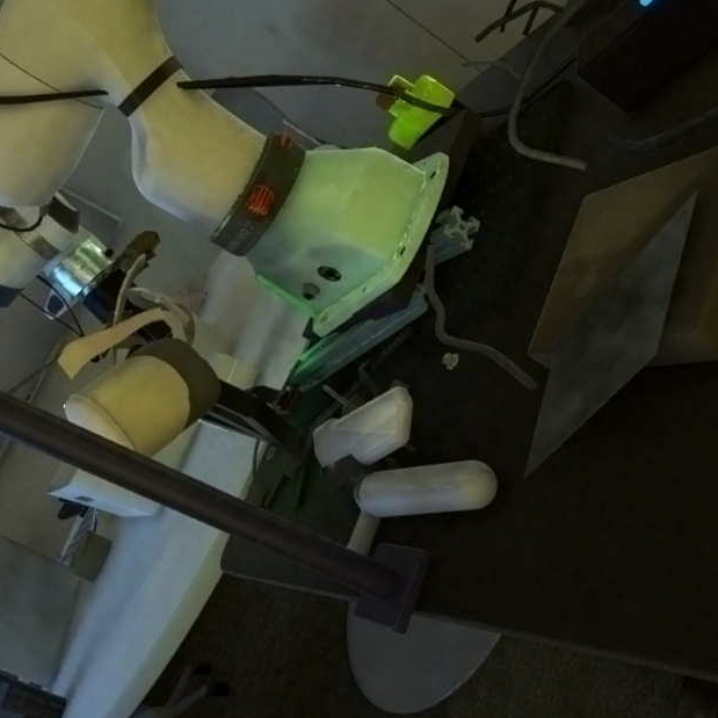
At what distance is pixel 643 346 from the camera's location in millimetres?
402

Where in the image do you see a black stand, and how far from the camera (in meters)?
(253, 422), 0.748 meters

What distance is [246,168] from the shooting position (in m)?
0.713

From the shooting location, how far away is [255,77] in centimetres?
71.6

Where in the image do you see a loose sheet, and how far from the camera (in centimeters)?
(631, 307), 42.4 centimeters

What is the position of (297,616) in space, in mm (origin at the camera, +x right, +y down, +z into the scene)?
(-187, 783, 2370)

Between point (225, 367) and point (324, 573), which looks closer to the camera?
point (324, 573)

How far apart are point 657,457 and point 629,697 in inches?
39.92

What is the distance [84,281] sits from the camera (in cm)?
108.8

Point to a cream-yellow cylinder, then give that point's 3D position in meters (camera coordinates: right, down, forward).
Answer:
(140, 397), at (-0.188, 0.033, 0.670)

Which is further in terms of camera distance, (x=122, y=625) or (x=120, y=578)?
(x=120, y=578)

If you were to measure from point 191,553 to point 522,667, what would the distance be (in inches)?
29.16

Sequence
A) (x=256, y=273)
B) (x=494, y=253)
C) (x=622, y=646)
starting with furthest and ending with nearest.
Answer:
1. (x=256, y=273)
2. (x=494, y=253)
3. (x=622, y=646)

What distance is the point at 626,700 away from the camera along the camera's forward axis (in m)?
1.246

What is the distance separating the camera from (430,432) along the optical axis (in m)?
0.613

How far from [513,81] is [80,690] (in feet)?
3.586

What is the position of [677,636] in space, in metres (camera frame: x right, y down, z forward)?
(0.137, 0.119, 0.339)

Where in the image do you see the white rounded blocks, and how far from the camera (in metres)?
(381,479), 0.563 metres

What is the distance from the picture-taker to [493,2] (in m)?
2.597

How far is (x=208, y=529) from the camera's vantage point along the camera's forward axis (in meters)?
1.056

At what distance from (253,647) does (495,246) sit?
2.203 meters
